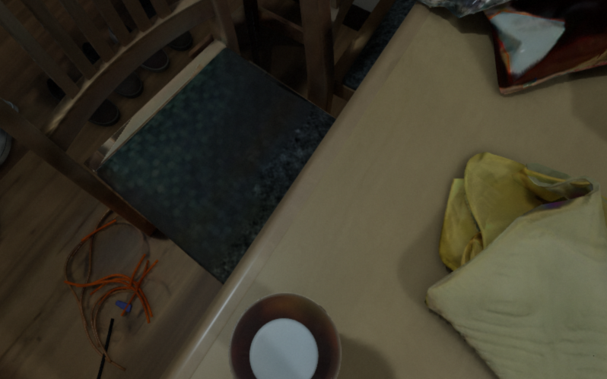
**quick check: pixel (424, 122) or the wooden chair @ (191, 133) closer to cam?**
Pixel (424, 122).

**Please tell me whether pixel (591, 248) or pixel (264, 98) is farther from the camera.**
Pixel (264, 98).

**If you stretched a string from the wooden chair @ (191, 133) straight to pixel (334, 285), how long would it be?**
490 mm.

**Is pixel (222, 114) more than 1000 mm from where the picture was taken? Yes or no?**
No.

